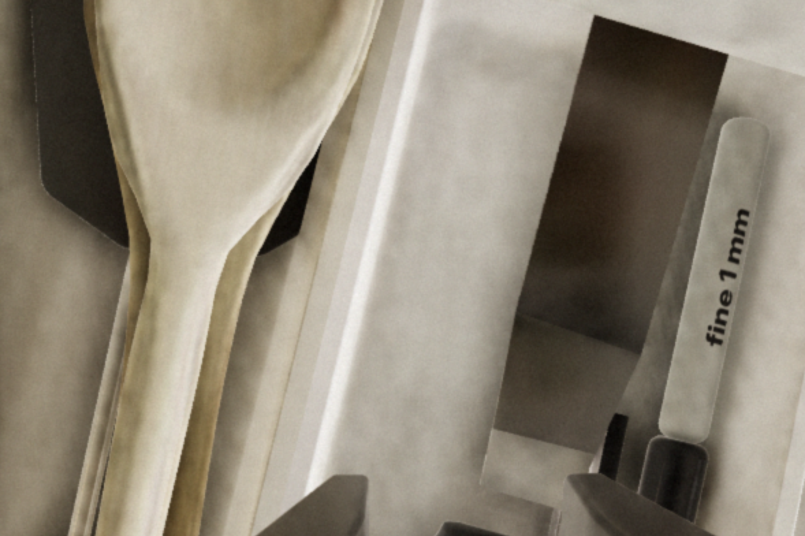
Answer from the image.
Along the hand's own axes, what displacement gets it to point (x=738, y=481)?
6.4 centimeters right / 3.8 centimeters down / 8.4 centimeters forward.

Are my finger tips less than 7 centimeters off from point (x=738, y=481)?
No.

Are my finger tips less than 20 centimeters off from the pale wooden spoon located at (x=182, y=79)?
Yes.

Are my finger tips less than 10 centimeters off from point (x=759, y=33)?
Yes.

